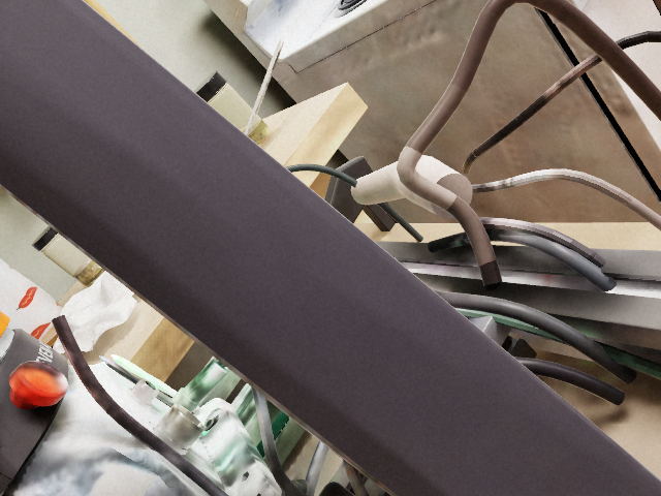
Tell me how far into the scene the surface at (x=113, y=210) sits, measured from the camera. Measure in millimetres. Depth: 152 millimeters.
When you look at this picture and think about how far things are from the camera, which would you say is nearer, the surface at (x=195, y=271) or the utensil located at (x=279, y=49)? That's the surface at (x=195, y=271).
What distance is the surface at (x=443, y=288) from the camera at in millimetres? That's 347 millimeters.
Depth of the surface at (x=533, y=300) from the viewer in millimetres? Maybe 291 millimeters.
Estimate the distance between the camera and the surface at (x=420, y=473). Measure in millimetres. I'd estimate 175 millimeters.
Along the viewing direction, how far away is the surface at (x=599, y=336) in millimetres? It's about 266 millimeters away.
